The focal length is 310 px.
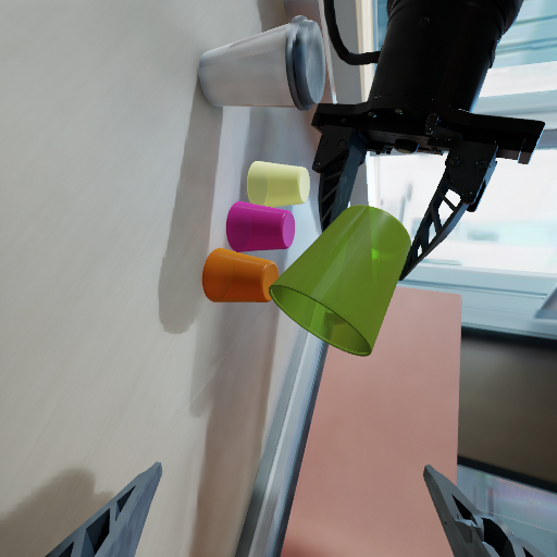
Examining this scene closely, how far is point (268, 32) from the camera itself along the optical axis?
32.1 centimetres

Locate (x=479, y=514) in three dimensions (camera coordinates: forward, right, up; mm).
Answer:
(81, 52, -61)

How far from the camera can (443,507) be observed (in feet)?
0.285

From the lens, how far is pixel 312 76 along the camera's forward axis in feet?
1.074

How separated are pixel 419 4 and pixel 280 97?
7.26 inches

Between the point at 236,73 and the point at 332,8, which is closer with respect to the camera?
the point at 332,8

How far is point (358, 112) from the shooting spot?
211mm

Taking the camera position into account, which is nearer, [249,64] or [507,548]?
[507,548]

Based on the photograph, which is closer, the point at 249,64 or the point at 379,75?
the point at 379,75

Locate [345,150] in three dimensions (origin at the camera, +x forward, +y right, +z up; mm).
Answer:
(220, 47, 89)

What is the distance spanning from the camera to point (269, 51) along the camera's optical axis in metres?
0.313

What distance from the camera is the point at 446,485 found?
0.089 metres

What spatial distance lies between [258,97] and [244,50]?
4.4cm

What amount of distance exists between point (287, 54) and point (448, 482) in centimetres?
34.8

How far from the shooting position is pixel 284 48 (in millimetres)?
305

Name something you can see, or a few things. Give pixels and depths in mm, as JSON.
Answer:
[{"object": "yellow plastic cup", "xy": [280, 178], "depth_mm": 469}, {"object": "coffee cup", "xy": [294, 52], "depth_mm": 302}, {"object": "green plastic cup", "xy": [354, 307], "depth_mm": 172}, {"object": "orange plastic cup", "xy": [239, 268], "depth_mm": 397}, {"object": "pink plastic cup", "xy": [246, 235], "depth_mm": 440}]

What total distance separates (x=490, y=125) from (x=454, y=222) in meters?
0.055

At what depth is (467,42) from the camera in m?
0.171
